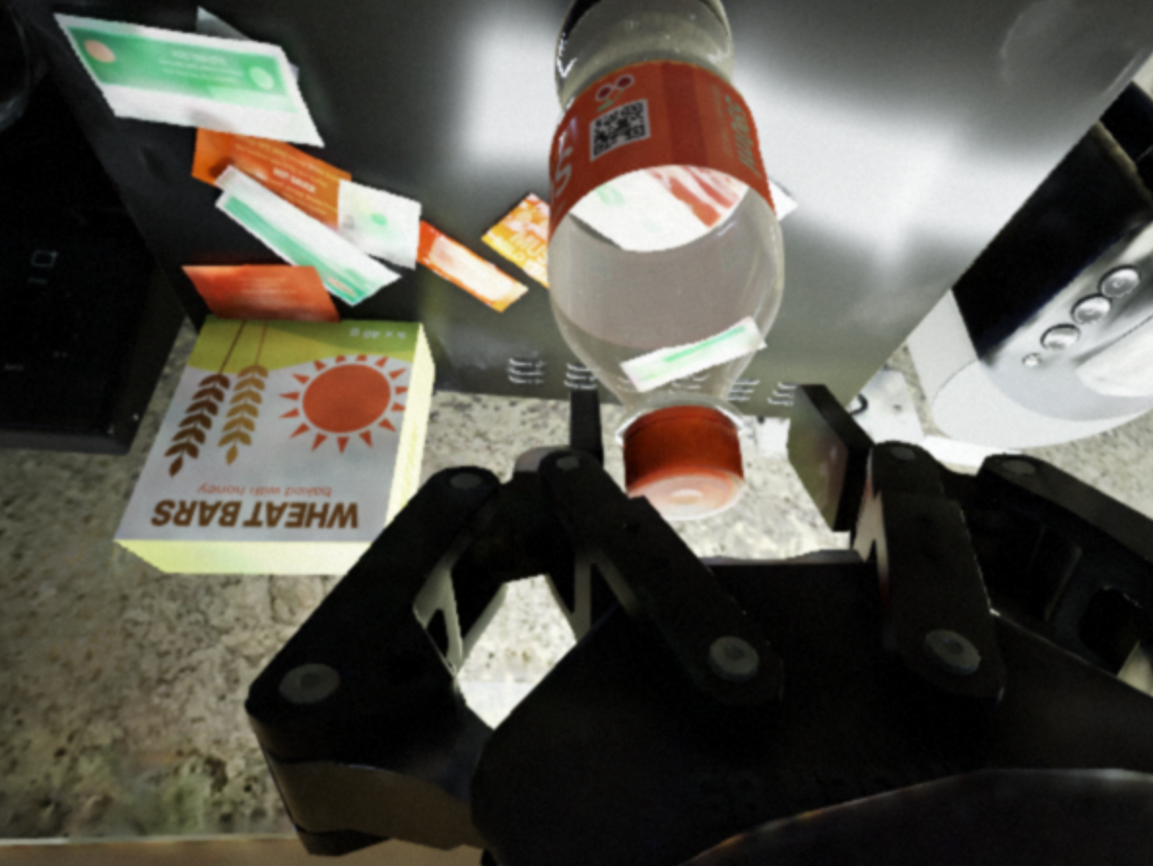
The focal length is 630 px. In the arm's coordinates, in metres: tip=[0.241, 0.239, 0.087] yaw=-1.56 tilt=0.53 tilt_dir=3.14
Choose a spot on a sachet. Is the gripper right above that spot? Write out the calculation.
Sachet: at (344, 257)
Where the gripper would land: (652, 90)
Gap right in the image ≈ -0.164 m
Gap up in the image ≈ -0.111 m
Image right, in the arm's axes = (cos(yaw), sin(yaw)) = (cos(-1.56), sin(-1.56)) = (0.011, -1.000)
Image up, in the arm's axes = (-sin(yaw), cos(yaw)) = (1.000, 0.011)
Move = gap right · image right + gap up · image up = -0.164 · (0.011, -1.000) + (-0.111) · (1.000, 0.011) = (-0.113, 0.163) m
New position = tip + move = (0.241, 0.239) + (-0.113, 0.163) = (0.128, 0.402) m
Distance to move = √((-0.113)² + 0.163²) = 0.198 m
Lined up (within 0.02 m)? 0.198 ≥ 0.02, so no
